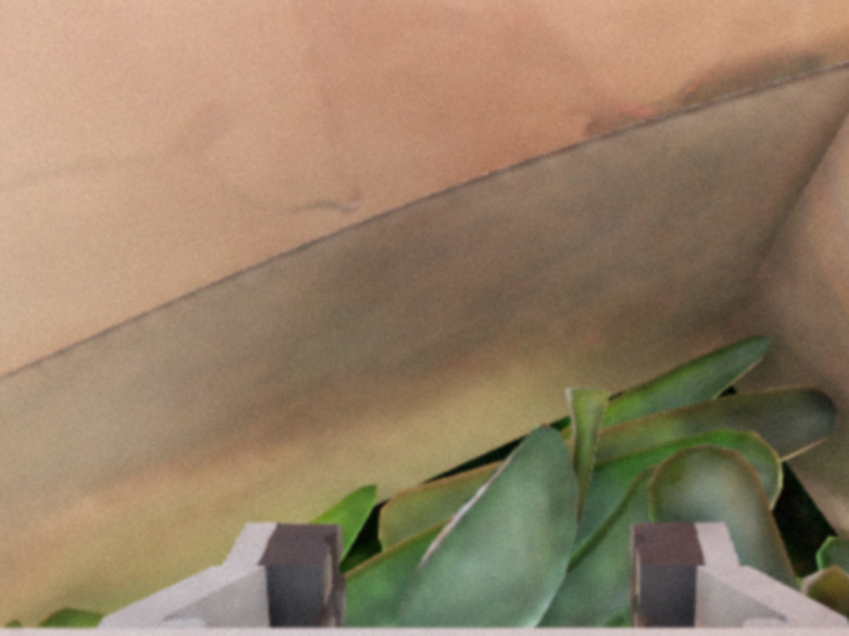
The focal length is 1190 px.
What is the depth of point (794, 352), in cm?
25.3
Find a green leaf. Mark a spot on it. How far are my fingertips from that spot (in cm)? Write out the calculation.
Where the fingertips would meet: pixel (487, 560), depth ≈ 19.2 cm
Green leaf: pixel (507, 548), depth ≈ 19.8 cm
Forward = object depth − fingertip depth = 19.8 − 19.2 = 0.6 cm
Right of the fingertips ≈ 0.3 cm
Down from the fingertips ≈ -0.1 cm
Straight-line distance = √(forward² + right² + down²) = √(0.6² + 0.3² + (-0.1)²) = 0.7 cm
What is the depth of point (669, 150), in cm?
19.7
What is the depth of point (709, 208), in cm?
22.0
